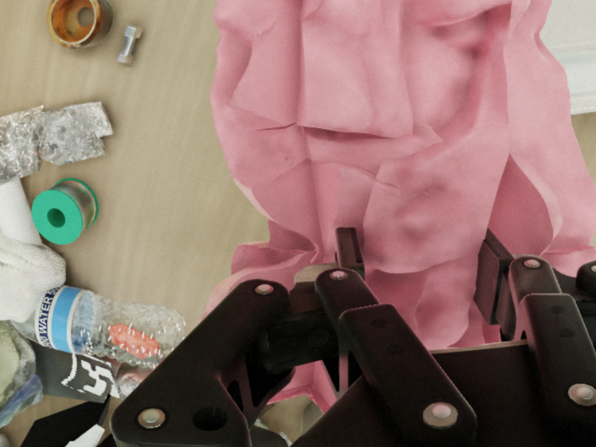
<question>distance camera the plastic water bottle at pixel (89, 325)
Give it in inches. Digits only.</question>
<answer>15.9</answer>
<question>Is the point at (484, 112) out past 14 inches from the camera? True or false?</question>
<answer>false</answer>
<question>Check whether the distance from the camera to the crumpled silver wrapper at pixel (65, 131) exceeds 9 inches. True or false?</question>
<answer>true</answer>
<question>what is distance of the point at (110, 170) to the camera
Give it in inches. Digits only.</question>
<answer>15.8</answer>
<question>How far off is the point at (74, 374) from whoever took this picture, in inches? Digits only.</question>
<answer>18.2</answer>
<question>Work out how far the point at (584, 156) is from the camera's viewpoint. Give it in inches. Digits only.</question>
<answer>14.9</answer>
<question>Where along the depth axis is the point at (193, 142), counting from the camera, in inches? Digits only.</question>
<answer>15.3</answer>
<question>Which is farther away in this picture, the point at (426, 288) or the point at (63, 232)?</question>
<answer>point at (63, 232)</answer>
